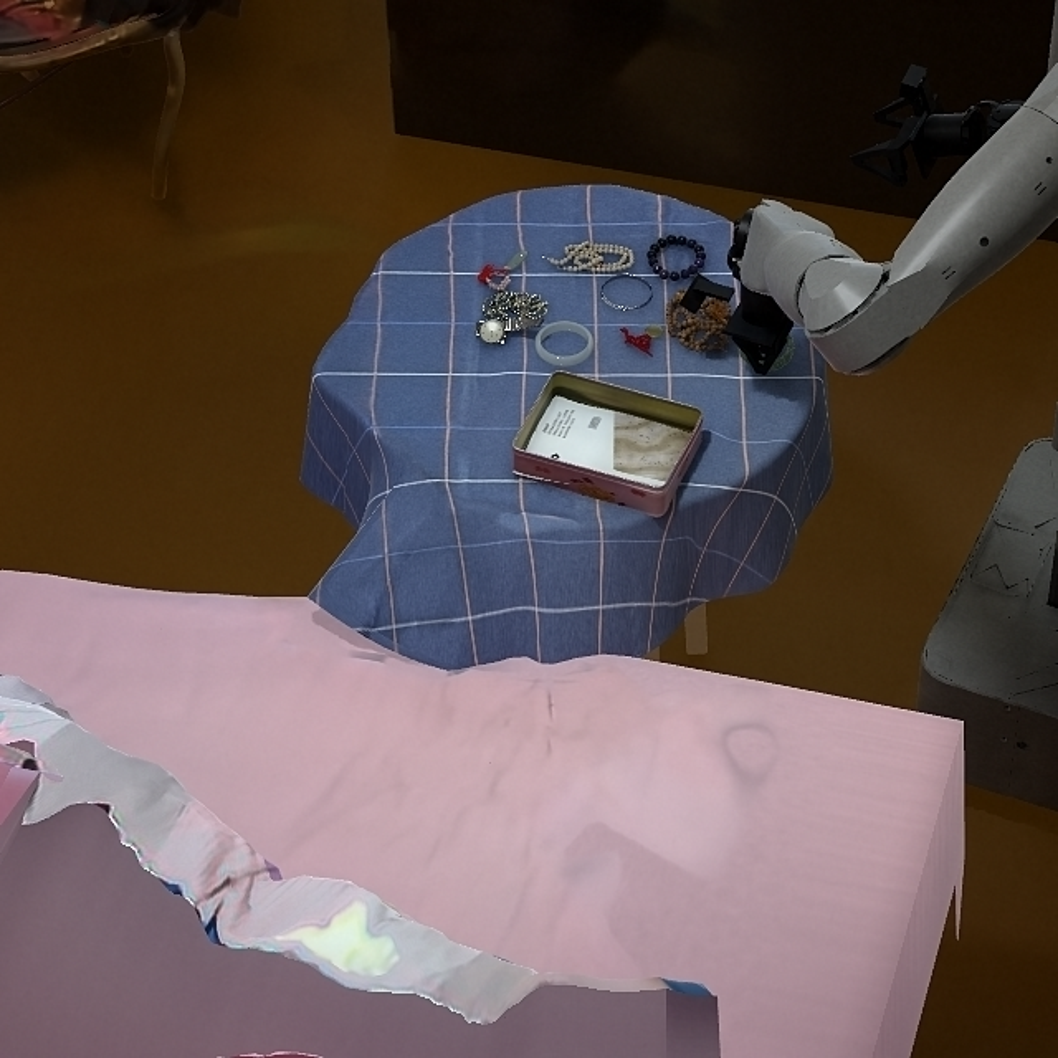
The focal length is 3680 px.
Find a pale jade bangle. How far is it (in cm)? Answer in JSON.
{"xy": [582, 354], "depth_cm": 467.1}
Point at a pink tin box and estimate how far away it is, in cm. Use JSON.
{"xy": [576, 386], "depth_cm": 461.0}
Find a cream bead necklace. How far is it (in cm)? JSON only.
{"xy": [617, 266], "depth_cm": 479.7}
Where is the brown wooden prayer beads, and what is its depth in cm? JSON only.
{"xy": [713, 309], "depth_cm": 471.5}
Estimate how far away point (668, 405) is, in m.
4.571
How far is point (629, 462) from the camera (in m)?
4.551
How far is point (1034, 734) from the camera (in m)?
4.865
